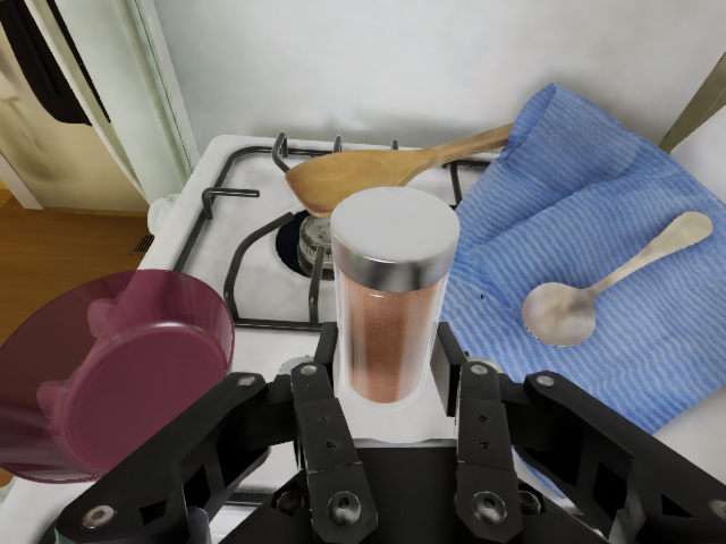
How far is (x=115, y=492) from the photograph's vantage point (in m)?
0.079

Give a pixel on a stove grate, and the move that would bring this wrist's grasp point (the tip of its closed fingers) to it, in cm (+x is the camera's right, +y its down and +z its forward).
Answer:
(266, 325), offset (-7.8, 0.8, 10.1)

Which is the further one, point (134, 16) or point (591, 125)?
point (134, 16)

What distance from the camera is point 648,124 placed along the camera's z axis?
48.6 centimetres

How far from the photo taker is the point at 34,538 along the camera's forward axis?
7.41 inches

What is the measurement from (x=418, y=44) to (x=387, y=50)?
3.5 centimetres

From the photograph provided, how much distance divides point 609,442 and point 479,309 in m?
0.166

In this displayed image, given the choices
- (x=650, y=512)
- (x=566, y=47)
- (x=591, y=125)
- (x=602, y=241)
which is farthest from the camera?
(x=566, y=47)

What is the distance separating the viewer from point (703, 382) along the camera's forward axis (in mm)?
243

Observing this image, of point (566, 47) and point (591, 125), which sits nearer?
point (591, 125)

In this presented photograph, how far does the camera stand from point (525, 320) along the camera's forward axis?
0.728ft

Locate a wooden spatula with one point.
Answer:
(345, 169)

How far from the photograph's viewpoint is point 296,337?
0.268 m

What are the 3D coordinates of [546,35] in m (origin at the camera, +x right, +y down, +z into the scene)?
(0.199, -0.257, 0.419)

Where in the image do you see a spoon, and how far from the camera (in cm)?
(551, 302), 25.0 cm

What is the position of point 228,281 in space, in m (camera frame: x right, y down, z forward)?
(-0.091, 0.007, 0.262)

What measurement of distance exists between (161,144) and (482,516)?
1.976 feet

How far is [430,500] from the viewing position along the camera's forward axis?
8.1cm

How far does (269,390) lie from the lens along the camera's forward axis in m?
0.122

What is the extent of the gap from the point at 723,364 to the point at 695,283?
0.191 feet
